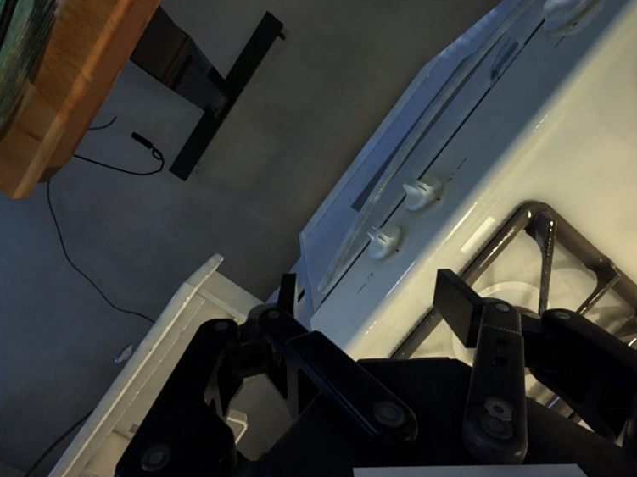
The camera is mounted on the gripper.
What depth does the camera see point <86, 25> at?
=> Approximately 38.9 cm.
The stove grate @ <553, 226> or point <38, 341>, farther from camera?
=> It's point <38, 341>.
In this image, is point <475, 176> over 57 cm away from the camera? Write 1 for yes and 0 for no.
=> 0
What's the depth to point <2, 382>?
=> It's about 131.1 cm away.
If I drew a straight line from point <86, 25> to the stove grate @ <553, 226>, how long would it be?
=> 58.5 cm or so.
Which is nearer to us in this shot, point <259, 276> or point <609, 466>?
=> Point <609, 466> is the nearer one.
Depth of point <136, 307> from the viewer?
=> Its depth is about 128.5 cm.
